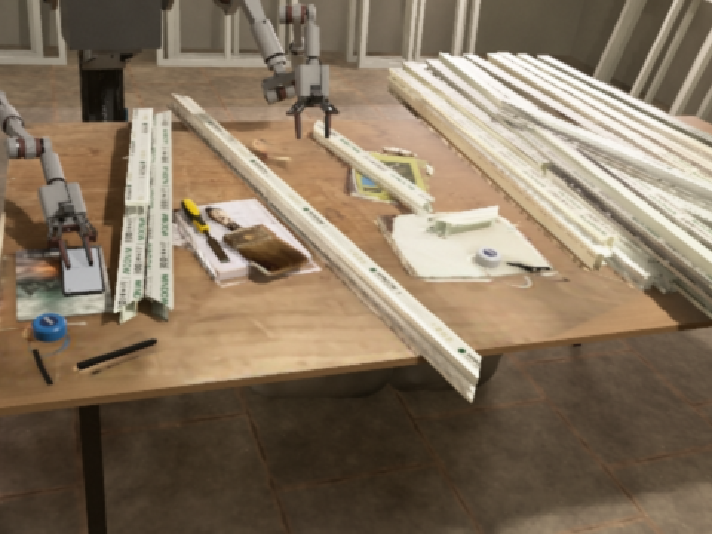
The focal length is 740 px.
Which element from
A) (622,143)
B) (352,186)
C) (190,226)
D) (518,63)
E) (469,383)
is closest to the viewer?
(469,383)

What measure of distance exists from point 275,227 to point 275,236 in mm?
77

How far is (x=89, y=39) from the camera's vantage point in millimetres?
2126

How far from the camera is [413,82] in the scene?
2752 millimetres

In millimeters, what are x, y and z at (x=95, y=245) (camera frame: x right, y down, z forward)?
(-578, -48, 1624)

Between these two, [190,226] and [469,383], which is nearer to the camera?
[469,383]

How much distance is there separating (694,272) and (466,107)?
1.062 metres

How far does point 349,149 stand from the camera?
219.0 centimetres

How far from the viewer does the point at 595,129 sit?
92.38 inches

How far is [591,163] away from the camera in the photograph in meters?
2.069

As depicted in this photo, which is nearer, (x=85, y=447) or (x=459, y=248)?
(x=85, y=447)

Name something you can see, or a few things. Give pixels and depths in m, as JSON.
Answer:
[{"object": "long white profile", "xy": [389, 298], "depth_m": 1.529}]

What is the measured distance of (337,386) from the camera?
8.716 feet

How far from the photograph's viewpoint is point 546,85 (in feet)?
8.865

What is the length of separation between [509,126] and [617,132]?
33.0cm

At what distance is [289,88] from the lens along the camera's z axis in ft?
7.258

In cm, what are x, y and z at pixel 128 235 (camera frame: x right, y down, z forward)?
(-50.2, -7.0, 161.7)

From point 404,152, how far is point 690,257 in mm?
927
